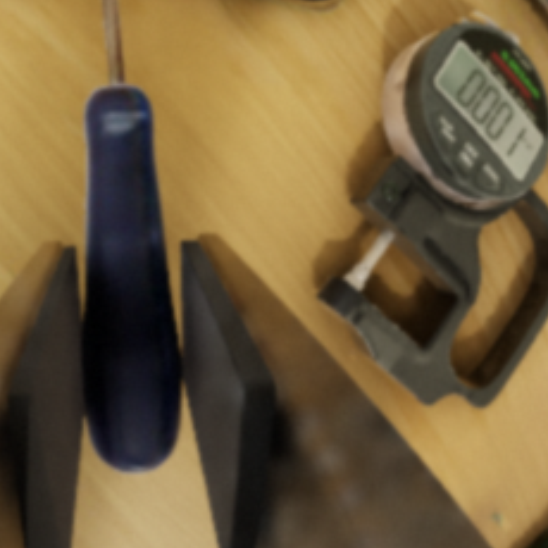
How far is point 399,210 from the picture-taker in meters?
0.146

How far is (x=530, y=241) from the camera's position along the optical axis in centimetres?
18.4

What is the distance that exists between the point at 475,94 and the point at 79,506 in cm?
18.0

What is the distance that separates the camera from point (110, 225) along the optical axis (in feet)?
0.263

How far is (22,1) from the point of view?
0.124 metres

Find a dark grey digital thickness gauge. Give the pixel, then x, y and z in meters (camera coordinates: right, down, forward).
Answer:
(456, 120), at (0.055, -0.044, 0.140)

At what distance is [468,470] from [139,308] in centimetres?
16.7

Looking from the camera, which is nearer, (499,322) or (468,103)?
(468,103)

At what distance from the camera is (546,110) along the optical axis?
0.149 meters

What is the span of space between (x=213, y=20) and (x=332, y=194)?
0.064m

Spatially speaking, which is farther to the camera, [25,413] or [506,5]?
[506,5]

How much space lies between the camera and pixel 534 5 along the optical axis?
0.176 metres

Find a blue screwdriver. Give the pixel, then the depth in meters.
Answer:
(146, 365), 0.081 meters

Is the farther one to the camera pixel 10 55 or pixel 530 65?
pixel 530 65

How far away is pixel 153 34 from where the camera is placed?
137 mm

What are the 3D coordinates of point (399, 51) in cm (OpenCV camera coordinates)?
(4.6, -7.4, 16.0)

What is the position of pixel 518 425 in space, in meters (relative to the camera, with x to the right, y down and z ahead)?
(0.107, 0.060, 0.194)

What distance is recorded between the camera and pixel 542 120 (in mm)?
149

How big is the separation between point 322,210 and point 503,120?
0.066 metres
